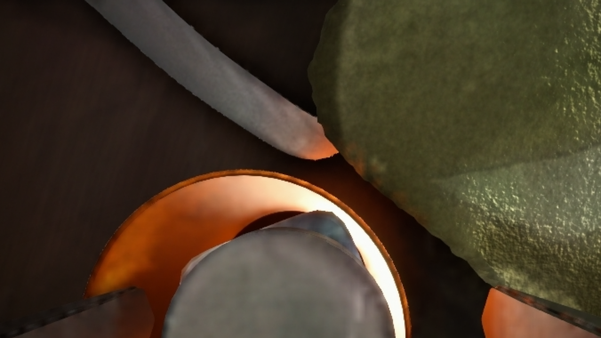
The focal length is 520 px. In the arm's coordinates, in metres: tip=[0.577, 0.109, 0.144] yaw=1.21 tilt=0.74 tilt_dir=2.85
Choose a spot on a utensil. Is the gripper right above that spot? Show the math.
Utensil: pixel (159, 34)
Where the gripper would land: (337, 263)
Offset right in the image ≈ -0.070 m
Offset up in the image ≈ 0.089 m
Image right, in the arm's axes = (cos(yaw), sin(yaw)) = (cos(1.21), sin(1.21)) = (0.353, 0.936)
Image up, in the arm's axes = (-sin(yaw), cos(yaw)) = (-0.936, 0.353)
Move = offset right × image right + offset up × image up = -0.070 × (0.353, 0.936) + 0.089 × (-0.936, 0.353) = (-0.108, -0.034) m
Target = tip + move = (0.577, 0.109) + (-0.108, -0.034) = (0.469, 0.075) m
Length of the move = √((-0.108)² + (-0.034)²) = 0.113 m
Lined up (within 0.02 m)? 0.113 ≥ 0.02, so no
